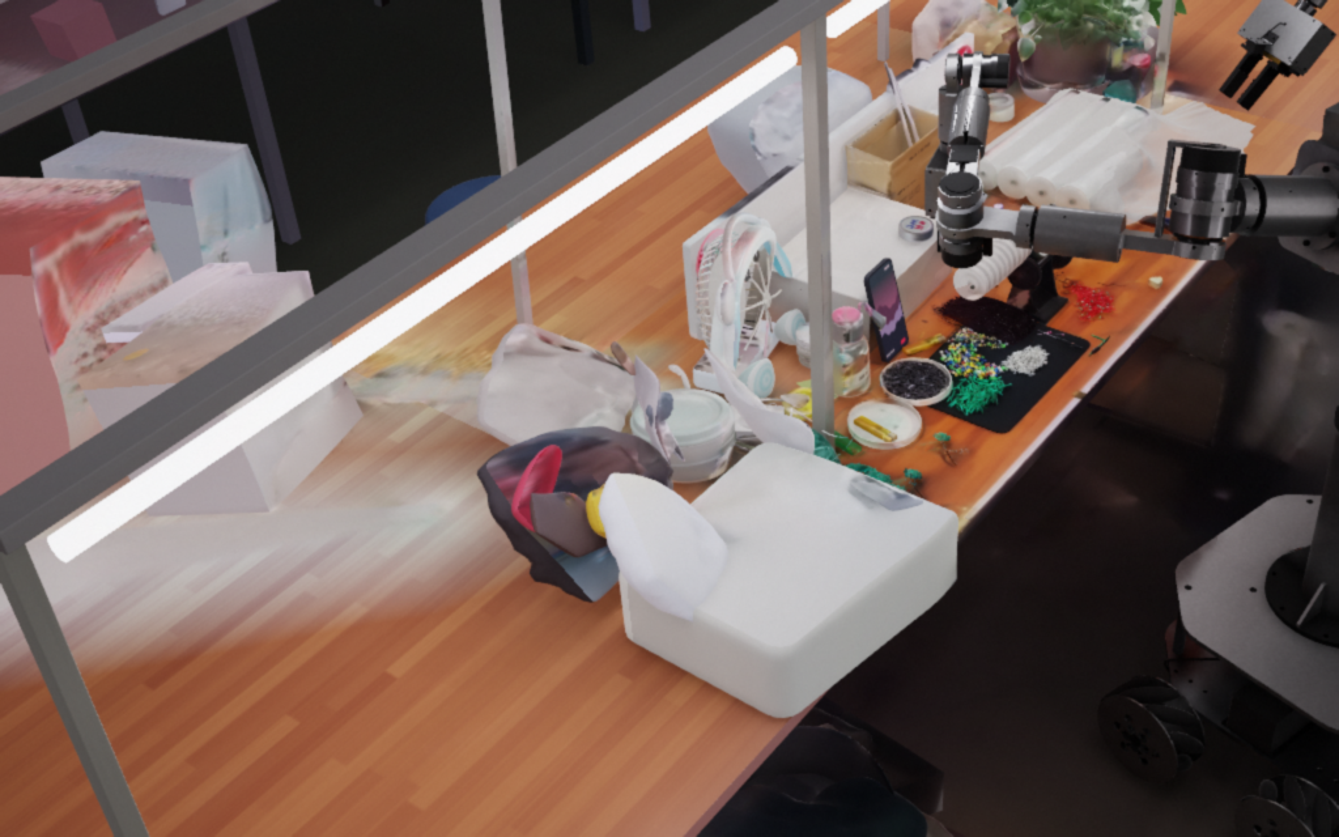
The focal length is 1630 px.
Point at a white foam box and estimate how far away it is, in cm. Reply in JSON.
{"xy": [793, 591], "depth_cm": 213.6}
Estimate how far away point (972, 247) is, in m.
2.294
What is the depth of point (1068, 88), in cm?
336.3
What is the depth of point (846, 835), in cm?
239.2
